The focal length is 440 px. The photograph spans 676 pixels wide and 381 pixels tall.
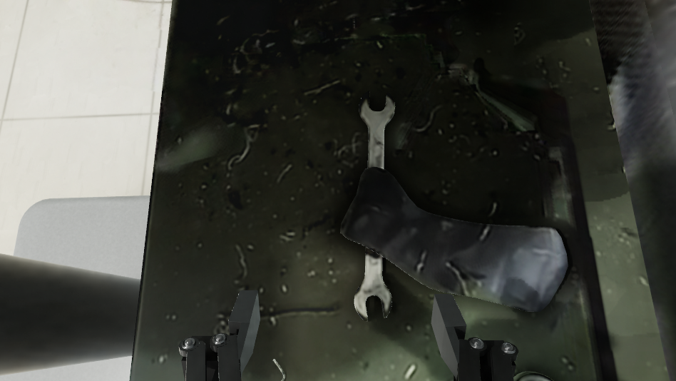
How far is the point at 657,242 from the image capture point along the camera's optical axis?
148 millimetres

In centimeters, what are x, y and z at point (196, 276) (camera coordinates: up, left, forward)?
(-5.5, 9.0, 27.7)

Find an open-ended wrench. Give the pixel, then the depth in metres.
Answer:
[380, 119], 0.296 metres

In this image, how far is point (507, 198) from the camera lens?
0.280m

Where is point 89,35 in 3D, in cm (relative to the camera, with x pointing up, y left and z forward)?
(46.0, 73.7, 129.3)

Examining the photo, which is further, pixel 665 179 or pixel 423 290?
pixel 423 290

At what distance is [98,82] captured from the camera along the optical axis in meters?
1.245

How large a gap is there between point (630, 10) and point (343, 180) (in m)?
0.175

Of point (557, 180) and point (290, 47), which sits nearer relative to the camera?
point (557, 180)

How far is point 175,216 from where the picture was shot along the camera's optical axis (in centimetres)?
28.9

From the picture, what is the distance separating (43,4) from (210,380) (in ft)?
5.233

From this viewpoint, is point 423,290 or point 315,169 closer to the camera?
point 423,290

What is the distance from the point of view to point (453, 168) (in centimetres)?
28.8

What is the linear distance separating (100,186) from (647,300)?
1209 millimetres

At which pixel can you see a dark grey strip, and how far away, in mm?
[484,250], 267 mm

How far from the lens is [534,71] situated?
0.304 m

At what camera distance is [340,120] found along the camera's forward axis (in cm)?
30.2

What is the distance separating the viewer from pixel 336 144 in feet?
0.976
